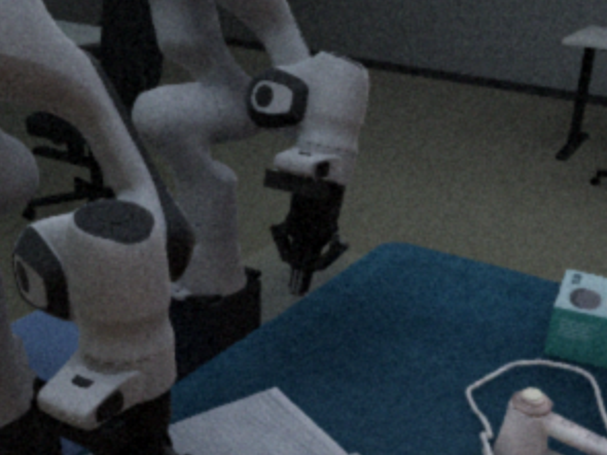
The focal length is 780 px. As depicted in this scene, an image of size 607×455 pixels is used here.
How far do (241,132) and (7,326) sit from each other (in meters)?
0.527

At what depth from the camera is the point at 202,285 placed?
147.8cm

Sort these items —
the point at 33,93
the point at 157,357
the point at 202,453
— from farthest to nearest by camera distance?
the point at 202,453, the point at 33,93, the point at 157,357

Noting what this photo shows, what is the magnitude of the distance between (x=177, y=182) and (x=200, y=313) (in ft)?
0.829

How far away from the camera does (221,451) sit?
3.491 ft

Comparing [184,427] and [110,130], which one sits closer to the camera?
[110,130]

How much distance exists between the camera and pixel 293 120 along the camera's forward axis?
1.117 m

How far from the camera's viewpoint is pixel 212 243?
4.790 feet

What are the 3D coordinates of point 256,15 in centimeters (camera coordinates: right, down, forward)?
(-7.2, -32.7, 124.2)

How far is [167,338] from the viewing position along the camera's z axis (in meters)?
0.749

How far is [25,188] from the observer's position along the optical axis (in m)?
1.078

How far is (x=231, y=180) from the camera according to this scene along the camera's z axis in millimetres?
1443

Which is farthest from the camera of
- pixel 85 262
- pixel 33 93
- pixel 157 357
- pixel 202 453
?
pixel 202 453

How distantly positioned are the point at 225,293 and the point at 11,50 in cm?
79.8

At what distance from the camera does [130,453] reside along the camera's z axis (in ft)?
2.588

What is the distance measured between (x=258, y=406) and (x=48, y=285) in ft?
1.666

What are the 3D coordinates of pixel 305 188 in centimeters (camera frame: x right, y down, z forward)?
(0.3, -5.3, 107.0)

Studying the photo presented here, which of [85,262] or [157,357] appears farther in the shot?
[157,357]

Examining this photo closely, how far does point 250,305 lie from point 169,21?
0.551 metres

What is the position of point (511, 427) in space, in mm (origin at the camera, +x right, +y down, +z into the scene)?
(282, 271, 1028)

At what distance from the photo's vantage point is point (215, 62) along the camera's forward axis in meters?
1.381

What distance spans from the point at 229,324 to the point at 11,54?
842 millimetres

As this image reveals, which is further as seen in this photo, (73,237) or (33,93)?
(33,93)
